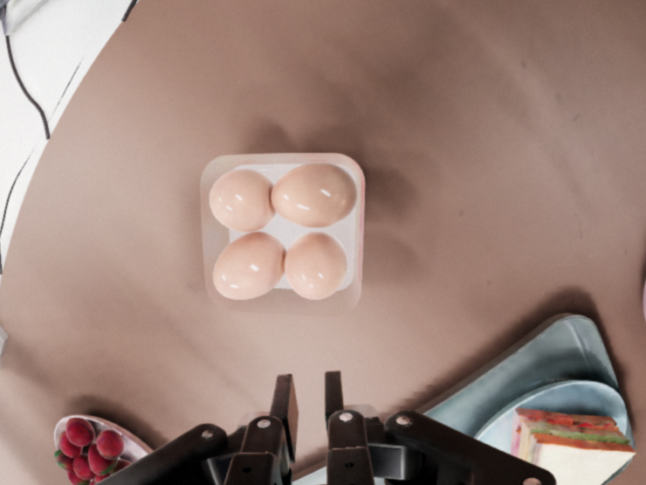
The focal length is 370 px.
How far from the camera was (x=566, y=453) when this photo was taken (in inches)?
7.81

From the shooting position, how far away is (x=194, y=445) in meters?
0.097

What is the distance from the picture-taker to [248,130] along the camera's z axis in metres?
0.247

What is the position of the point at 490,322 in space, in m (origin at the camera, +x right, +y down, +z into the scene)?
(0.128, 0.059, 0.255)

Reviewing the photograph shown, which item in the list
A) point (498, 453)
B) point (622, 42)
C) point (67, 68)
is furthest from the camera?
point (67, 68)

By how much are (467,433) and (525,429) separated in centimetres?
6.2

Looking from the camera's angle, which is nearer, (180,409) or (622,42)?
(622,42)

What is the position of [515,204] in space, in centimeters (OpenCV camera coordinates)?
(13.8, -3.0, 23.7)

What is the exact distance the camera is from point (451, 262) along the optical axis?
0.250 m

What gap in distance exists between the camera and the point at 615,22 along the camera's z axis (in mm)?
197

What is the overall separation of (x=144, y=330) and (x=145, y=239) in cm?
8.2

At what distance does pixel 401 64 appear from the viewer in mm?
228

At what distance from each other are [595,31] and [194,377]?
447 millimetres

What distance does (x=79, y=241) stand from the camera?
0.277m

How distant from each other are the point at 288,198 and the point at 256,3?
15.7cm

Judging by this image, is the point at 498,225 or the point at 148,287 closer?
the point at 498,225

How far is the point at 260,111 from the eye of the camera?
244 millimetres
